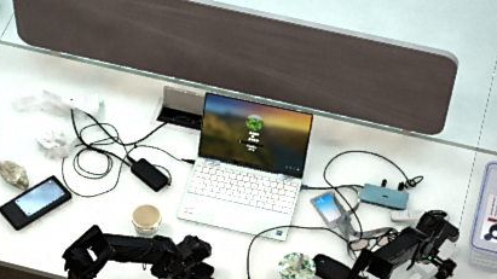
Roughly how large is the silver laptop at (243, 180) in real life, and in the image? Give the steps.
Actual span ≈ 35.0 cm
Edge pixels: (232, 230), (261, 102)
Span in the image = √((261 − 232)² + (230 − 102)²) = 131 px
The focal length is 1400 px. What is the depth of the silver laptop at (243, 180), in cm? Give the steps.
Depth = focal length × actual span ÷ span in the image = 1400 × 35.0 ÷ 131 = 374.0 cm
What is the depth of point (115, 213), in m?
3.75
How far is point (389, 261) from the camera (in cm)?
322.8
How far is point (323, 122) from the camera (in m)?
3.94
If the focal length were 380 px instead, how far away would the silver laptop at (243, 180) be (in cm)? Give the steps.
Depth = focal length × actual span ÷ span in the image = 380 × 35.0 ÷ 131 = 101.5 cm
